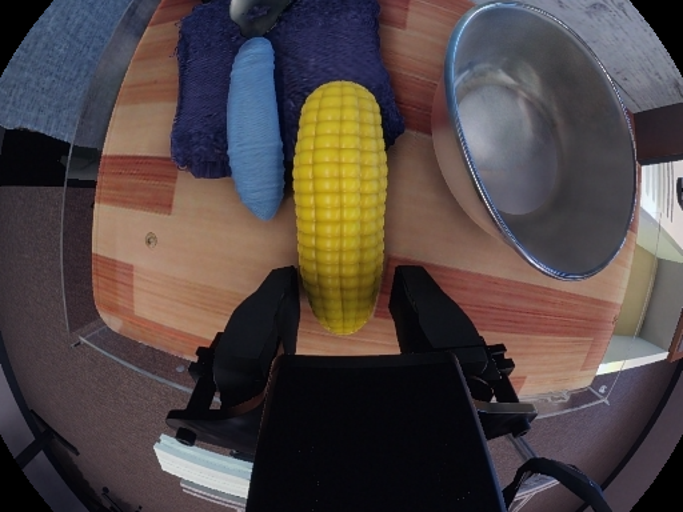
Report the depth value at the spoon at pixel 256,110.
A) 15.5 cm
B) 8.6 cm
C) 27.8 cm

B

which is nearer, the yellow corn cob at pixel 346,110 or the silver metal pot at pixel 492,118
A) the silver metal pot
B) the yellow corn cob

B

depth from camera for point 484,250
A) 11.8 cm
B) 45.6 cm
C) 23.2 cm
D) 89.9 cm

A

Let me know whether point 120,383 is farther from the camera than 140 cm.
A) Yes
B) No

B

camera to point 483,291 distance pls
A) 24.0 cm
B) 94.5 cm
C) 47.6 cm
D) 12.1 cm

D

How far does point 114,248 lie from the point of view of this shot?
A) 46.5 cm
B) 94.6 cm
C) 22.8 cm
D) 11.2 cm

D

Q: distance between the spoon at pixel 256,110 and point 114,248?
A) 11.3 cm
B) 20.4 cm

A

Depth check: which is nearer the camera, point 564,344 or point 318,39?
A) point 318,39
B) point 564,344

A

